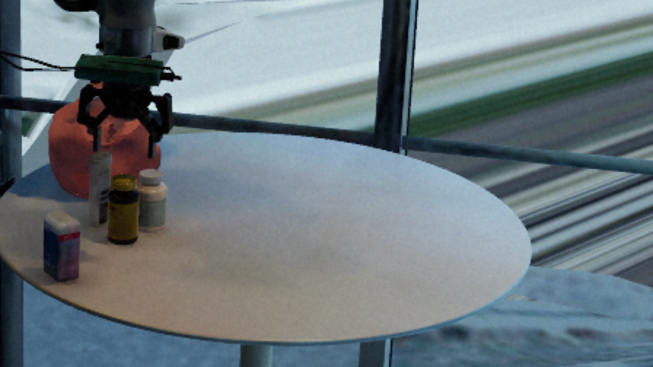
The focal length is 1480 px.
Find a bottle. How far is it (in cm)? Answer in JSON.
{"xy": [124, 211], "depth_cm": 235.0}
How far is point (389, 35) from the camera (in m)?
3.224
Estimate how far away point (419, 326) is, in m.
2.156
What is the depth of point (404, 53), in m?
3.230
